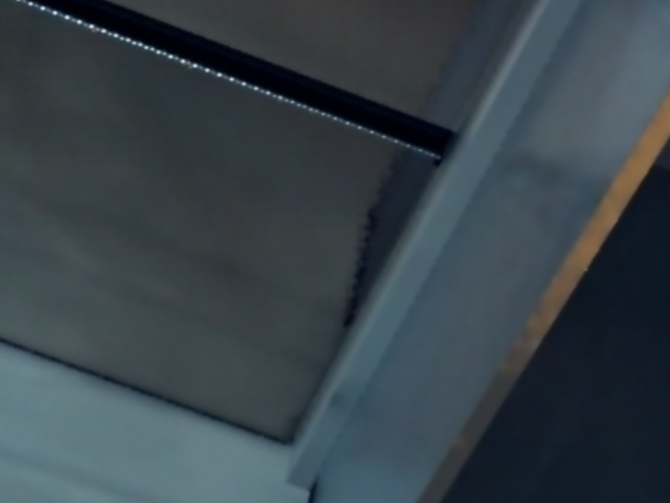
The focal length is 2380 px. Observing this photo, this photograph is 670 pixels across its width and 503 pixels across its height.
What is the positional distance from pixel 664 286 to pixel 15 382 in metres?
0.973

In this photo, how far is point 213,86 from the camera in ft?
8.144

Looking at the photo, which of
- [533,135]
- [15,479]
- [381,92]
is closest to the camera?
[533,135]

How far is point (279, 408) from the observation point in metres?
2.805

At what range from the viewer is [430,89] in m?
2.442

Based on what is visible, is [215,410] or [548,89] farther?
[215,410]

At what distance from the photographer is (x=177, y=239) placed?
104.00 inches

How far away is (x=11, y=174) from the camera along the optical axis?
8.571 feet

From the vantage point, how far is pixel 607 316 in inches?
125.91

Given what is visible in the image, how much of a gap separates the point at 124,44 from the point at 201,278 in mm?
334

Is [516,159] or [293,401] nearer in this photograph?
[516,159]

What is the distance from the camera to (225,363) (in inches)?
108.90

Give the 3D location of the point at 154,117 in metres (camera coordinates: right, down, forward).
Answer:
(-0.191, -0.143, 2.523)

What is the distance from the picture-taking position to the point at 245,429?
2845mm

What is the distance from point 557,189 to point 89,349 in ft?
2.822

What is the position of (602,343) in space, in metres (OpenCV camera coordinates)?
(0.353, 0.121, 3.159)

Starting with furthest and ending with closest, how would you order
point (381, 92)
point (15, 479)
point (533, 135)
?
1. point (15, 479)
2. point (381, 92)
3. point (533, 135)

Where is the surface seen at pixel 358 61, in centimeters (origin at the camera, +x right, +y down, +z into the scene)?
(2.4, -19.4, 243.0)

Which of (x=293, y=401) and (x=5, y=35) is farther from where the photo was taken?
(x=293, y=401)

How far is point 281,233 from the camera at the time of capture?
2.611 metres

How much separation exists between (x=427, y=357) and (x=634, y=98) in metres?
0.534

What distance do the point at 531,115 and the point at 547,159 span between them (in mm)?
144

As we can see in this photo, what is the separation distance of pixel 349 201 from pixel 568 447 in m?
0.604
